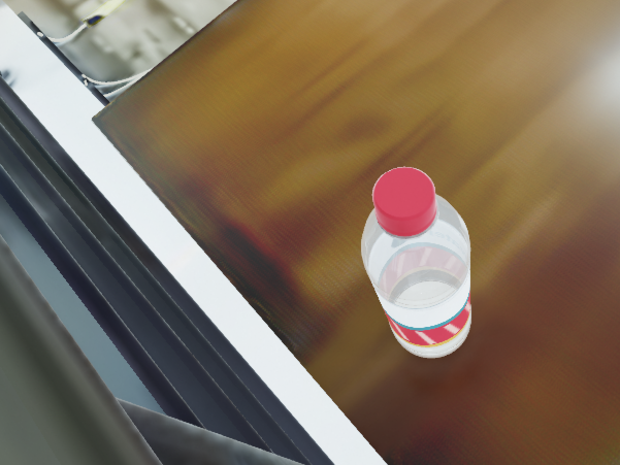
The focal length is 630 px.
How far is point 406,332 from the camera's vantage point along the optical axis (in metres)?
0.428

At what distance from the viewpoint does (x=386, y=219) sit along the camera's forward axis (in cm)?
30.5

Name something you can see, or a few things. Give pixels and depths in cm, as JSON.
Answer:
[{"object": "clear plastic water bottle", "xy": [430, 320], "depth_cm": 39.1}]

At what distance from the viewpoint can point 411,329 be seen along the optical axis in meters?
0.415

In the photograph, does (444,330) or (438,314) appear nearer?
(438,314)

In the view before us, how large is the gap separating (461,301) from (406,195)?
0.394ft

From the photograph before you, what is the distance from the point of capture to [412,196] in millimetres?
302

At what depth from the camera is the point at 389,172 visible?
311mm

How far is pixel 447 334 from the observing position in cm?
43.1

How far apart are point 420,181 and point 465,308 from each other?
0.147 metres

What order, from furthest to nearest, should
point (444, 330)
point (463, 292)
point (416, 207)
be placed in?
1. point (444, 330)
2. point (463, 292)
3. point (416, 207)

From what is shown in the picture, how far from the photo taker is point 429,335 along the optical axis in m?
0.423

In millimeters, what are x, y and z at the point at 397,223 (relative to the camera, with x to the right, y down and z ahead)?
(43, -5, 303)

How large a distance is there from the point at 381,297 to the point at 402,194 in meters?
0.102

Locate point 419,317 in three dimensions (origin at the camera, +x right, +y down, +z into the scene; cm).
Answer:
(6.9, 5.2, 38.4)

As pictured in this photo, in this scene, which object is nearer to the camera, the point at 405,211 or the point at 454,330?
the point at 405,211

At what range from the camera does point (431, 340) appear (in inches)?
17.14
